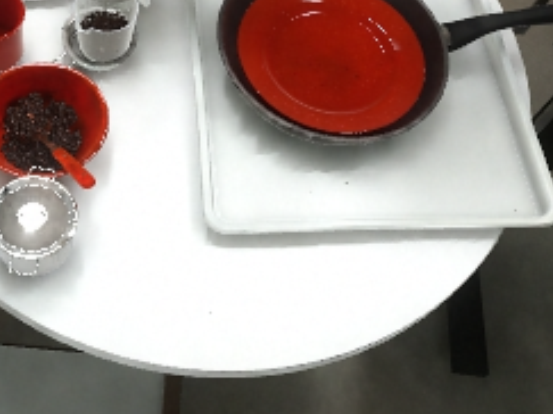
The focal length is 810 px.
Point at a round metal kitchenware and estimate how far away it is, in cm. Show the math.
Pixel: (23, 230)
Endpoints: (31, 175), (31, 259)
Size in the image = 259 - 175 = 84 px
True size ≈ 9.8 cm
Distance = focal length * true size / size in the image = 810 * 9.8 / 84 = 94.5 cm
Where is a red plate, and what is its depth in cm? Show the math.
Pixel: (365, 51)
Endpoints: (239, 56), (422, 56)
Size in the image = 422 - 239 = 183 px
True size ≈ 25.4 cm
Distance = focal length * true size / size in the image = 810 * 25.4 / 183 = 112.4 cm
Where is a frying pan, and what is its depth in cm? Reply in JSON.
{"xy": [460, 35], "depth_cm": 109.7}
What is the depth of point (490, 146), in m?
1.07
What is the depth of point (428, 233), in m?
1.00
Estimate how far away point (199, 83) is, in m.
1.05
